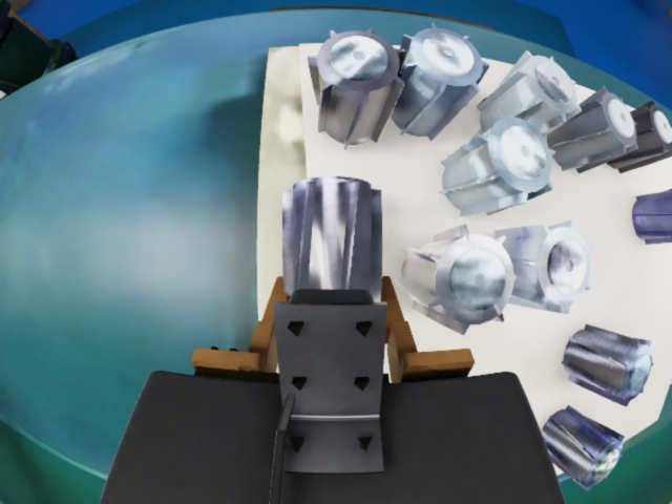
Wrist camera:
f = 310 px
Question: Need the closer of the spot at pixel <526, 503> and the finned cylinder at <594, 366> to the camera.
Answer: spot at pixel <526, 503>

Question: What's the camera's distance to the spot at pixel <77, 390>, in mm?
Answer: 197

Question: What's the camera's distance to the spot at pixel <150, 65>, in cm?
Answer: 20.7

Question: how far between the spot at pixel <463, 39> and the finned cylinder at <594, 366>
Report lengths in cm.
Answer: 22.8

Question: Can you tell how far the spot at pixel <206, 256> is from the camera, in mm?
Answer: 202

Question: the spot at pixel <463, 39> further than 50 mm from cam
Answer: yes

